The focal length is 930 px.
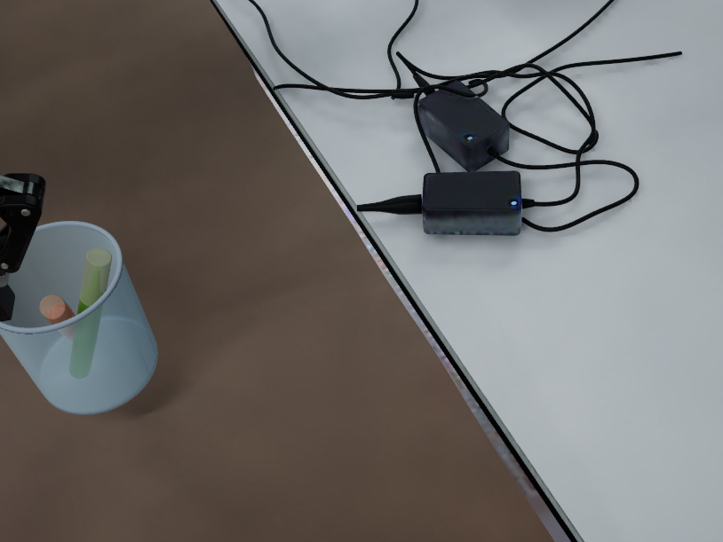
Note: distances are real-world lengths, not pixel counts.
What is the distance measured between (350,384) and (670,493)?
0.230 metres

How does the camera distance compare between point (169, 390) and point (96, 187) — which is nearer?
point (169, 390)

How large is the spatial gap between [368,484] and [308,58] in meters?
0.495

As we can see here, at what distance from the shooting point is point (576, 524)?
582mm

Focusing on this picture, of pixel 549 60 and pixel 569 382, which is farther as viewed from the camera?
pixel 549 60

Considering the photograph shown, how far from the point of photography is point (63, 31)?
3.360 ft

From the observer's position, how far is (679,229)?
74.4 cm

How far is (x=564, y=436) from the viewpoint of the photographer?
0.626 meters

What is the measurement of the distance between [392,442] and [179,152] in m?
0.377

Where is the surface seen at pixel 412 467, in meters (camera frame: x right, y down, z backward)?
(0.034, 0.132, -0.620)

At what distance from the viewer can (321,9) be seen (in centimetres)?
101.1

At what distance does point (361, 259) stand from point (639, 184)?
0.244 metres

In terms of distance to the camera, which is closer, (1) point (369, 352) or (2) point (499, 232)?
(1) point (369, 352)

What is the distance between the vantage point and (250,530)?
0.601 metres

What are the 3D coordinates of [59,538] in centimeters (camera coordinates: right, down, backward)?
(-19.9, 17.7, -61.0)

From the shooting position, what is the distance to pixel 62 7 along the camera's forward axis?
1.058 m

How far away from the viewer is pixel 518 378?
66.2 centimetres
